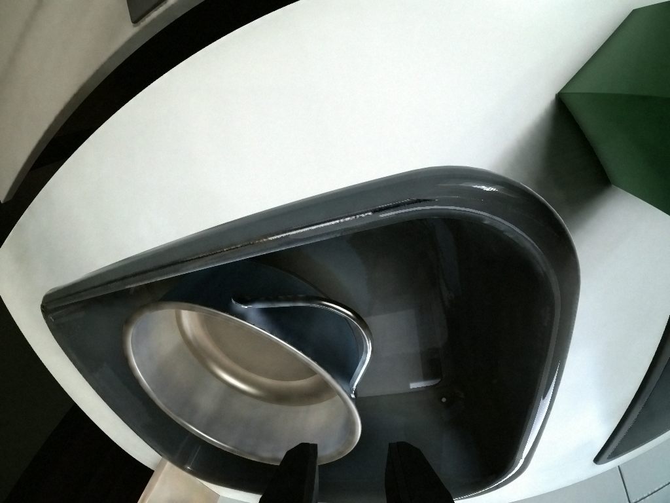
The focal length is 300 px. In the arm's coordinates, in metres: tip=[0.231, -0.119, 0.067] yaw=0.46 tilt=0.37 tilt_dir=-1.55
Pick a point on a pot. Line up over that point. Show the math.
Pot: at (233, 379)
Going straight down, the gripper lands at: (356, 433)
Error right in the picture ~ -0.088 m
Error up in the picture ~ -0.043 m (measured parallel to the ground, though from here the point appears above the landing spot)
Picture right, in the arm's axes = (cos(yaw), sin(yaw)) = (cos(0.46), sin(0.46)) = (0.896, 0.444)
Picture up, in the arm's axes = (-sin(yaw), cos(yaw)) = (-0.444, 0.896)
Move = error right * picture right + error up * picture up = -0.088 * (0.896, 0.444) + (-0.043) * (-0.444, 0.896) = (-0.060, -0.078) m
Goal = tip + move = (0.231, -0.119) + (-0.060, -0.078) = (0.171, -0.197) m
Length of the move = sqrt((-0.060)**2 + (-0.078)**2) = 0.098 m
Already lined up (within 0.02 m)? 0.098 >= 0.02, so no
